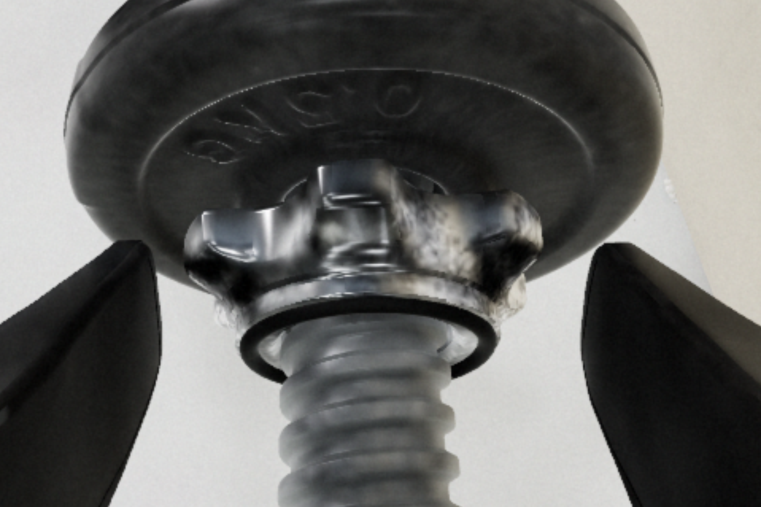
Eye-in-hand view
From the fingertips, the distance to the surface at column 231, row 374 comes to 42.3 cm.
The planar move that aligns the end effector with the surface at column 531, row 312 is 12.0 cm to the right and 24.0 cm down.
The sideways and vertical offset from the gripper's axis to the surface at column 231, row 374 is 8.7 cm to the left and 26.6 cm down.
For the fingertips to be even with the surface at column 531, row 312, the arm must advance 35.9 cm.
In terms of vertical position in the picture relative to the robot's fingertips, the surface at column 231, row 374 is further down.
